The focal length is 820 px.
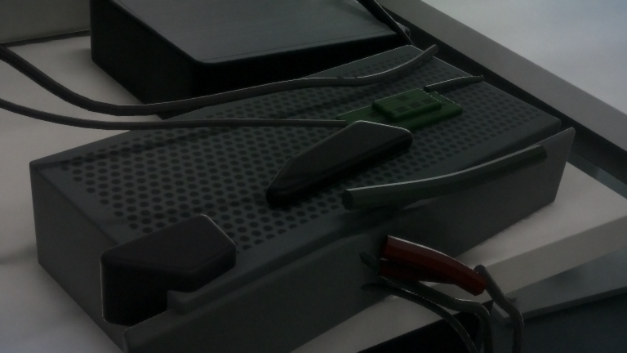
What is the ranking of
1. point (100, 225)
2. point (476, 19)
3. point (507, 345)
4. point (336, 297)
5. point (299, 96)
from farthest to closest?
point (507, 345) → point (476, 19) → point (299, 96) → point (336, 297) → point (100, 225)

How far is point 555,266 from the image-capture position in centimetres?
41.5

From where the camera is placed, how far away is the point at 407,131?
35.9 cm

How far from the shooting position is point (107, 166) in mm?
324

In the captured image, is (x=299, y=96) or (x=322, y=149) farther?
(x=299, y=96)

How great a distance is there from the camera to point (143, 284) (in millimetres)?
264

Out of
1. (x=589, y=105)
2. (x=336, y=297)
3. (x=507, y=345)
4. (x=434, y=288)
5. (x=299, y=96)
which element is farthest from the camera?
(x=507, y=345)

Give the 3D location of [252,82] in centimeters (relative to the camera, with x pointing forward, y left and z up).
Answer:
(43.7, 3.2, 5.0)

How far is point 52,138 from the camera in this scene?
43.8cm

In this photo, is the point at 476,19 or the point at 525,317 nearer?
the point at 476,19

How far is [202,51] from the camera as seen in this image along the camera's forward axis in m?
0.430

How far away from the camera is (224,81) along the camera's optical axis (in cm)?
42.6

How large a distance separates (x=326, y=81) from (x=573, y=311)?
50.07 inches

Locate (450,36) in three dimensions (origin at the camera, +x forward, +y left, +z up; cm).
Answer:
(56.4, -9.4, 9.6)

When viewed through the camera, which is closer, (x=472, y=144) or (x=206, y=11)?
(x=472, y=144)

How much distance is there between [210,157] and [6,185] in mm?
121

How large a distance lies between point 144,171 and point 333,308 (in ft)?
0.302

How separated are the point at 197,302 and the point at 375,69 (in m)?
0.207

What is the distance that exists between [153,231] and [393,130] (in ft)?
0.397

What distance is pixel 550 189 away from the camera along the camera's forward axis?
16.55 inches

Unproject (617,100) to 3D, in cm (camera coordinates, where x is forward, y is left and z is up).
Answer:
(46.6, -17.3, 4.3)

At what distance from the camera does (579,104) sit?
47.8 cm

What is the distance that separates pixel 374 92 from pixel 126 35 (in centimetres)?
15.8
